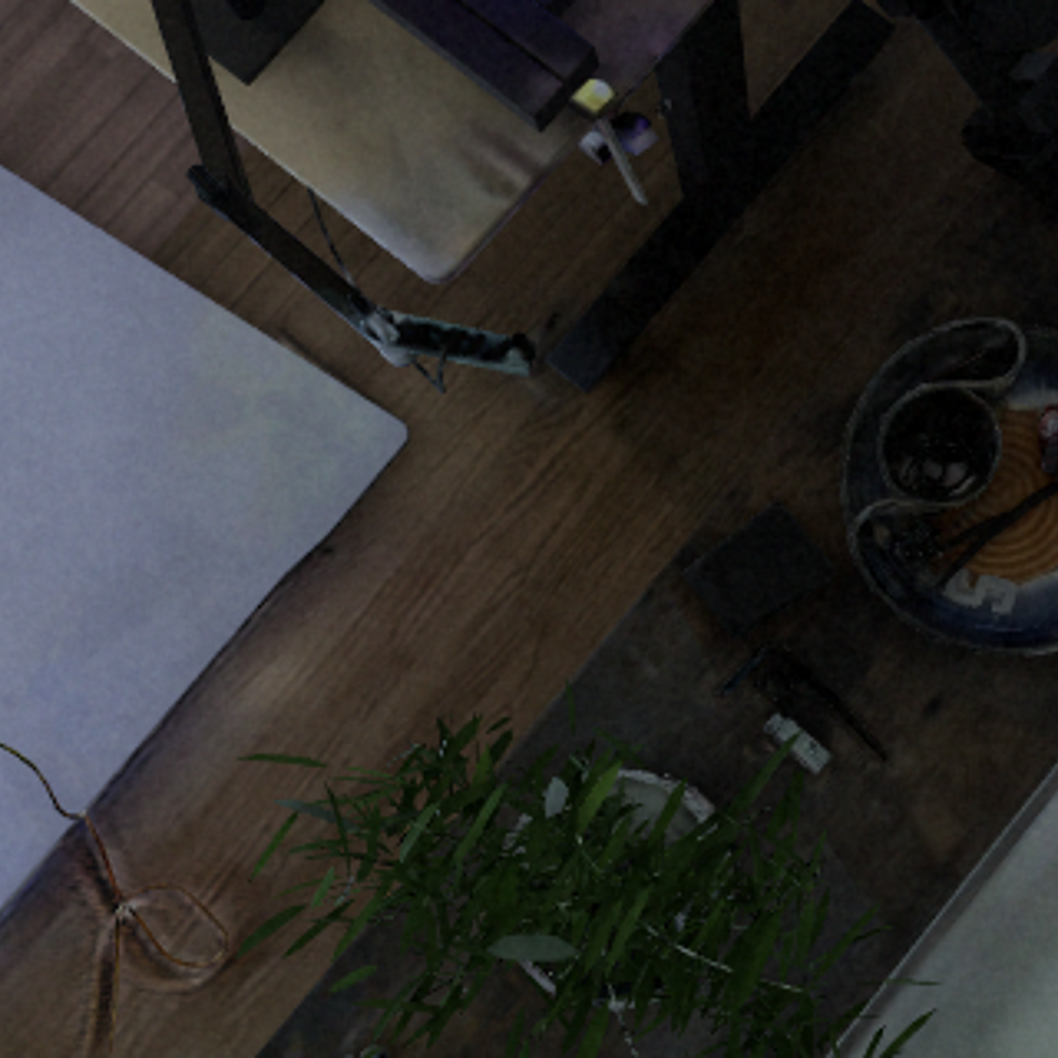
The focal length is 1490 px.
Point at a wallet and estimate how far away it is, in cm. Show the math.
Location: (758, 553)
Edges: (711, 610), (808, 535)
Size in the image = sqrt((808 - 711)^2 + (610 - 535)^2) = 123 px
True size: about 10.3 cm
Distance = focal length * true size / size in the image = 1490 * 10.3 / 123 = 124.8 cm
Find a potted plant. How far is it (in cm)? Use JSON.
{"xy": [603, 894], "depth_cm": 87.1}
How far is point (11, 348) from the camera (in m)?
2.131
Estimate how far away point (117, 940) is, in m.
1.988
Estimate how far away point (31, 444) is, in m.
2.106
